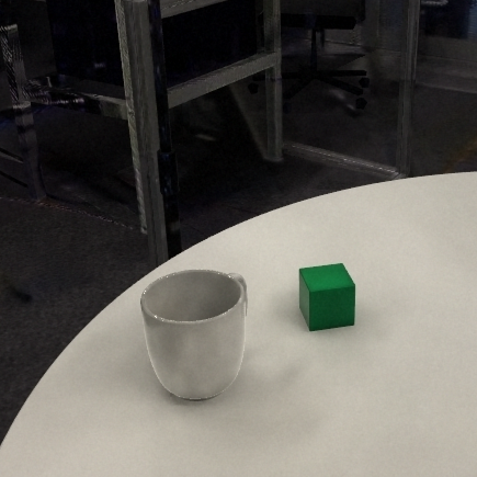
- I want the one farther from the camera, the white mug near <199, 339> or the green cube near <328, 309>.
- The green cube, by depth.
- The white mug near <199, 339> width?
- The white mug near <199, 339>: about 8.8cm.
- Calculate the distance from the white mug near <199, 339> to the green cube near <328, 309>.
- I get 18.2cm.
